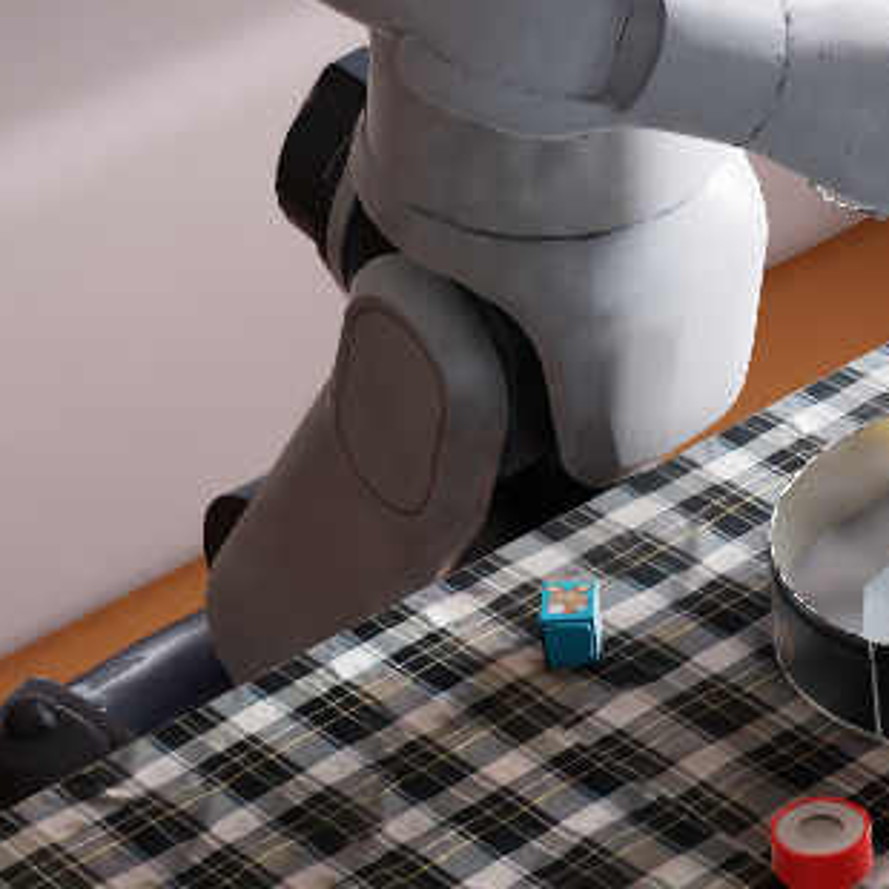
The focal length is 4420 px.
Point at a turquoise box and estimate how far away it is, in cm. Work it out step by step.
Pixel: (563, 632)
Opposite edges: (570, 582), (570, 664)
Span in the image = 664 - 582 = 82 px
Real span ≈ 4.8 cm
Distance from the camera = focal length * real span / span in the image = 4420 * 4.8 / 82 = 258.7 cm
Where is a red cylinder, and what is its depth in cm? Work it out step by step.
Pixel: (830, 853)
Opposite edges: (771, 843), (871, 843)
Span in the image = 871 - 771 = 100 px
Real span ≈ 5.2 cm
Distance from the camera = focal length * real span / span in the image = 4420 * 5.2 / 100 = 229.8 cm
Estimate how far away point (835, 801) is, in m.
2.30
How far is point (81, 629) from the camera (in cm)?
389.0
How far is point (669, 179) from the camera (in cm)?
259.4
